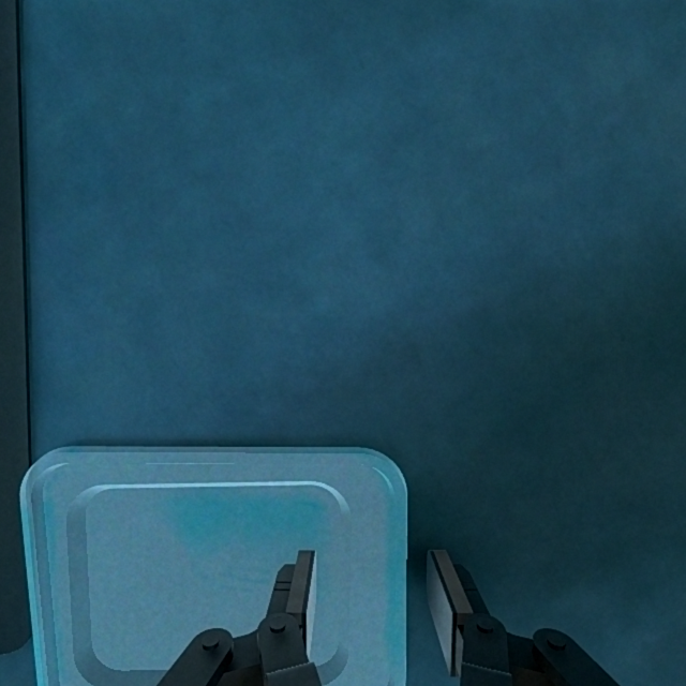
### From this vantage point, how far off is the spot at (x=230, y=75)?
approximately 15.6 centimetres

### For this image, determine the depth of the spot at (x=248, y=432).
approximately 17.1 centimetres

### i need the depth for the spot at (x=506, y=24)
approximately 15.5 centimetres

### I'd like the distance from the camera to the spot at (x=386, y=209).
approximately 16.2 centimetres

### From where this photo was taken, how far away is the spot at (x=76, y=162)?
approximately 15.9 centimetres

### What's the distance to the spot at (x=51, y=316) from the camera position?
approximately 16.6 centimetres

